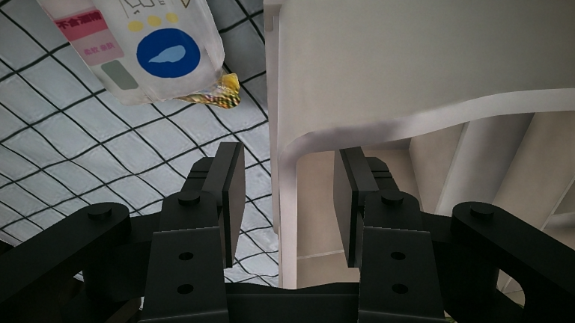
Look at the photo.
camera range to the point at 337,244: 17.6 cm.
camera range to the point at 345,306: 8.2 cm.
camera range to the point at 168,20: 31.6 cm.
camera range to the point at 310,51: 14.2 cm.
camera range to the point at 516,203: 21.0 cm.
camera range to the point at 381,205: 11.2 cm.
